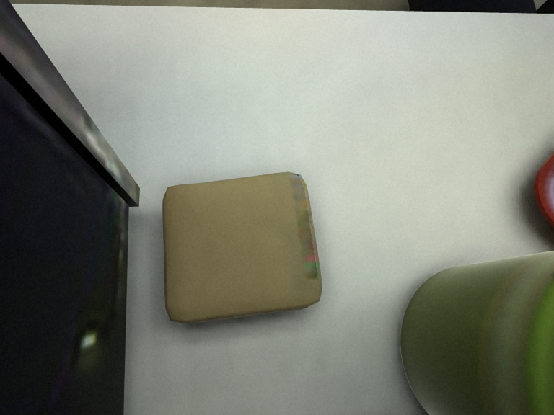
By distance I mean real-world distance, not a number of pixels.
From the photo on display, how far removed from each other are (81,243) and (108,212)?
0.027 m

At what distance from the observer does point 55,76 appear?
0.097m

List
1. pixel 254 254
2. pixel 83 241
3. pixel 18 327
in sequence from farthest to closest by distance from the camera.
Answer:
pixel 254 254 > pixel 83 241 > pixel 18 327

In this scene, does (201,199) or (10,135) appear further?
(201,199)

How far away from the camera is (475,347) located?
0.118 m

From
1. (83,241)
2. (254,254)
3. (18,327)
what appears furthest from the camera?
(254,254)

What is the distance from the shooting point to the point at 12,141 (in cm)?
8.4

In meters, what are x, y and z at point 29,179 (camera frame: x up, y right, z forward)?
(0.008, -0.072, 0.089)

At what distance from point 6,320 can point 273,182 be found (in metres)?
0.115

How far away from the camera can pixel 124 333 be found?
151 millimetres

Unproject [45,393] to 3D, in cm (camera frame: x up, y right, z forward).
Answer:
(-5.6, -6.9, 9.3)

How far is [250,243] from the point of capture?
0.152 metres

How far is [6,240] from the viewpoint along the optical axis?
0.080 meters

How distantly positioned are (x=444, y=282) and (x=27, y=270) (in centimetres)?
17.9

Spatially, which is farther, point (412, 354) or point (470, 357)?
point (412, 354)

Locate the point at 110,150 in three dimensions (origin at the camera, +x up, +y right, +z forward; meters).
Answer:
(0.025, -0.073, 0.135)

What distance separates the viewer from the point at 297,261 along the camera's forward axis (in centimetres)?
15.1

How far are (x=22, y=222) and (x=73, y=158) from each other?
3.5 centimetres

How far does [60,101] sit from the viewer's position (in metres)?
0.100

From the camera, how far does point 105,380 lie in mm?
130

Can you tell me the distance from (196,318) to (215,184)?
0.066 meters

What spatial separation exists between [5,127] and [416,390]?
20.8 cm

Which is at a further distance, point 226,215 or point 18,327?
point 226,215
